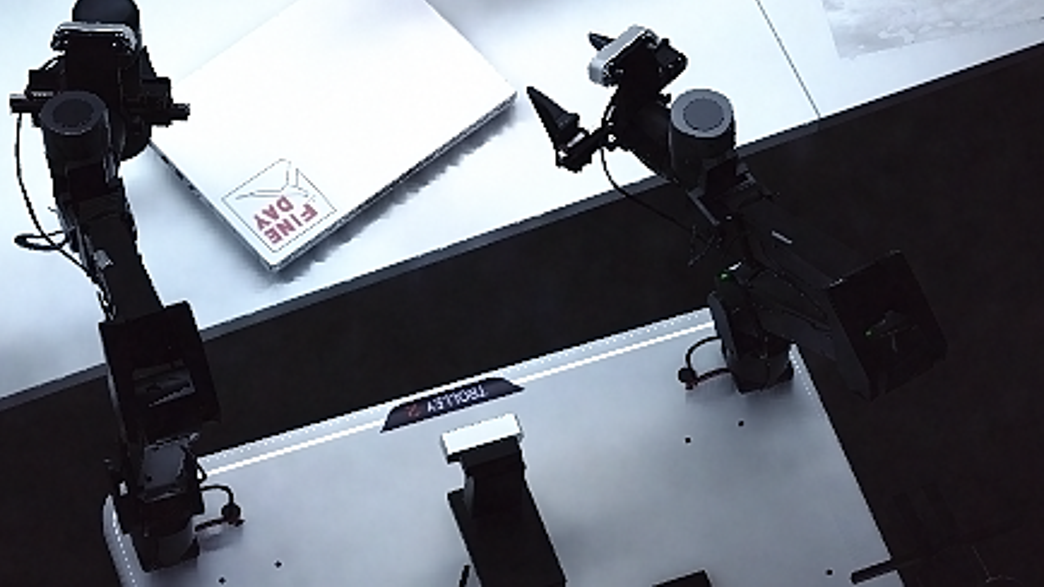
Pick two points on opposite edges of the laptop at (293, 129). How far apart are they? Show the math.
True span ≈ 32.2 cm
Endpoints: (199, 197), (446, 20)
Span in the image = √((446 − 199)² + (197 − 20)²) = 304 px
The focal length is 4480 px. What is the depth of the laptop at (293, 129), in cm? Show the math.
Distance from the camera = focal length × true span / span in the image = 4480 × 32.2 / 304 = 474.5 cm
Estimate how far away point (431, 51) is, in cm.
452.9
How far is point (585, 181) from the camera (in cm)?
448.3
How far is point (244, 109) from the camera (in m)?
4.49
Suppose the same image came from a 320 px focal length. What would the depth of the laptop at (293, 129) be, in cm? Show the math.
Distance from the camera = focal length × true span / span in the image = 320 × 32.2 / 304 = 33.9 cm
